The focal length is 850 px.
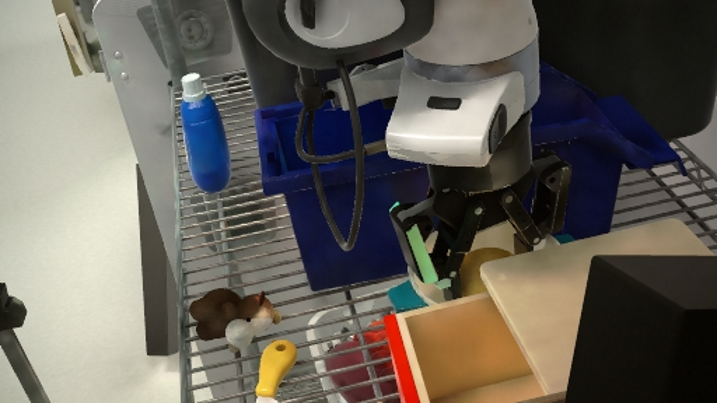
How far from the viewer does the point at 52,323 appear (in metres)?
1.967

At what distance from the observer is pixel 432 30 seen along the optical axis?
511mm

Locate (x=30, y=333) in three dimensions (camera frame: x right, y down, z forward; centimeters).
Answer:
(-75.1, 30.3, 194.7)

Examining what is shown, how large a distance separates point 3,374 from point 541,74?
1.492 metres

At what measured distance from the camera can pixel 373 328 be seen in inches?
28.05

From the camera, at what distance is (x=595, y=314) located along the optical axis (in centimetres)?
29.1

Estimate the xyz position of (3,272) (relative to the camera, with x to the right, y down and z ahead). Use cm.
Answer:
(-90.5, 18.0, 217.1)

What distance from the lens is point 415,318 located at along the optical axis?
22.73 inches

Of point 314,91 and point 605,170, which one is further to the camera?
point 605,170

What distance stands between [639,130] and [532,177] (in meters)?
0.190

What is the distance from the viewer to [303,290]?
4.716 feet

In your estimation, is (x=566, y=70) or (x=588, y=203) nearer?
(x=588, y=203)

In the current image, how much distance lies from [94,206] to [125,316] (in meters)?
0.542

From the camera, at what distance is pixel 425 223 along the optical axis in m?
0.603

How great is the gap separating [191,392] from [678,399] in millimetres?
511

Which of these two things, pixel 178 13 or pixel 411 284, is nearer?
pixel 411 284

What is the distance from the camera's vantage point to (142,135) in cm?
123.4
